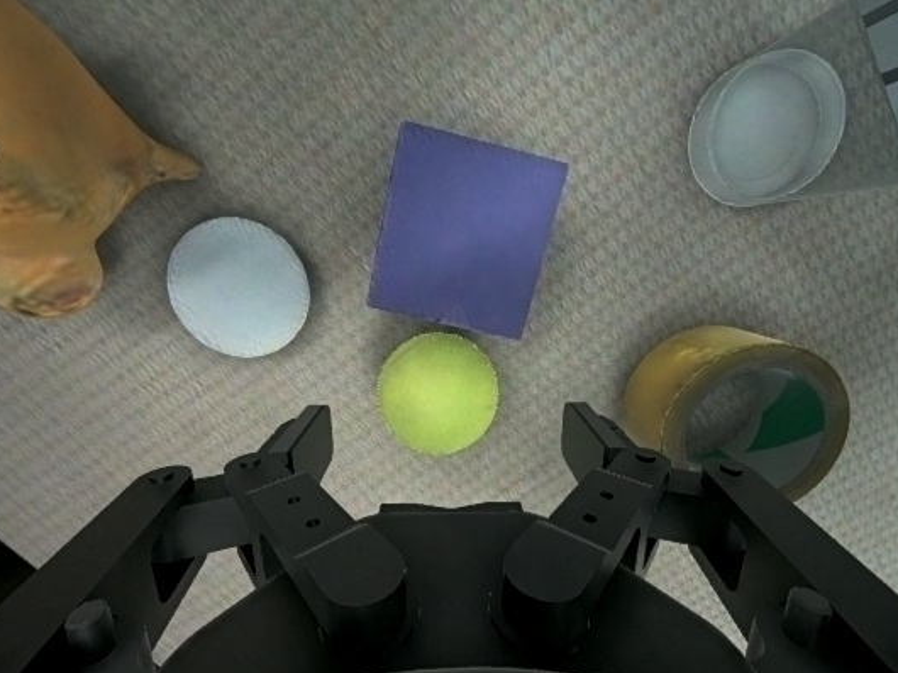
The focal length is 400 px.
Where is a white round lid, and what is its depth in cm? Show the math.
Position in the image: (263, 292)
Endpoints: (191, 333), (284, 240)
Size in the image = sqrt((284 - 191)^2 + (333 - 240)^2) = 132 px
Real size: about 7.6 cm
Distance = focal length * real size / size in the image = 400 * 7.6 / 132 = 23.0 cm
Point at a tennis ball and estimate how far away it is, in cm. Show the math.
Position in the image: (436, 409)
Endpoints: (423, 452), (452, 334)
Size in the image = sqrt((452 - 423)^2 + (452 - 334)^2) = 122 px
Real size: about 6.2 cm
Distance = focal length * real size / size in the image = 400 * 6.2 / 122 = 20.3 cm
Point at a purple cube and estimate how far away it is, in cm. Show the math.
Position in the image: (441, 272)
Endpoints: (438, 321), (485, 142)
Size in the image = sqrt((485 - 438)^2 + (321 - 142)^2) = 185 px
Real size: about 7.2 cm
Distance = focal length * real size / size in the image = 400 * 7.2 / 185 = 15.6 cm
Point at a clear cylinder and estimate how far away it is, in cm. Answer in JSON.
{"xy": [868, 73], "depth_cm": 12.7}
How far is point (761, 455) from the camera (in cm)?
24.8
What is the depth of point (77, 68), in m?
0.167
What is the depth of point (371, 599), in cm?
5.4
